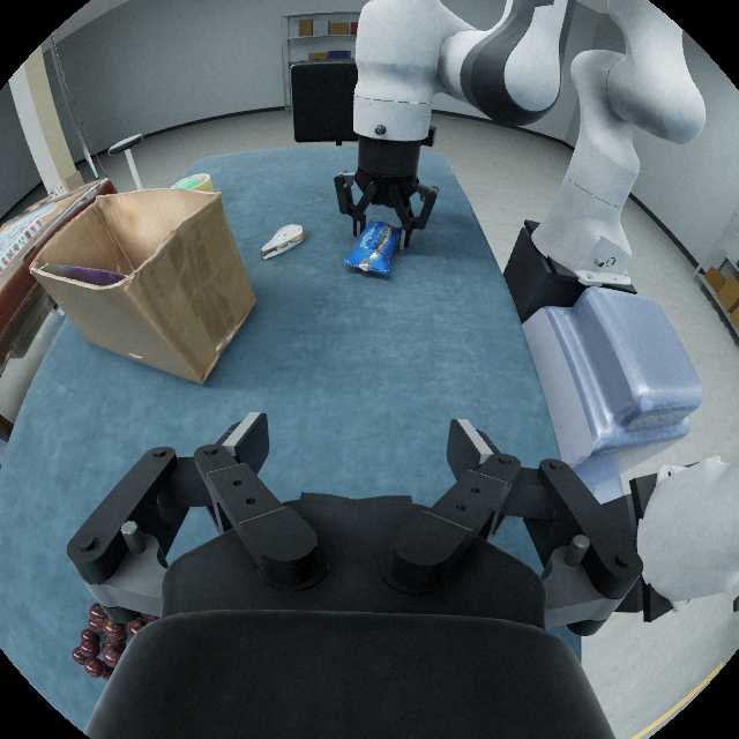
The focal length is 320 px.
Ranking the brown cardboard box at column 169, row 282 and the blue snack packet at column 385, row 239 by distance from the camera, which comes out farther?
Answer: The blue snack packet.
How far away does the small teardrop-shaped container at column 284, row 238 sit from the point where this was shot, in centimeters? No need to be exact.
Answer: 43 cm.
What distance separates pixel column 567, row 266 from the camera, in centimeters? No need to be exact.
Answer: 45 cm.
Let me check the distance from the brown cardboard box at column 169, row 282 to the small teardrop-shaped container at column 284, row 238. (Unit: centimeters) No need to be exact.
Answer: 25 cm.
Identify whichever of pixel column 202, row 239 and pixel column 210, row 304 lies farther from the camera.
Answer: Pixel column 210, row 304.
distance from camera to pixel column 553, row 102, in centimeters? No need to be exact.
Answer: 18 cm.
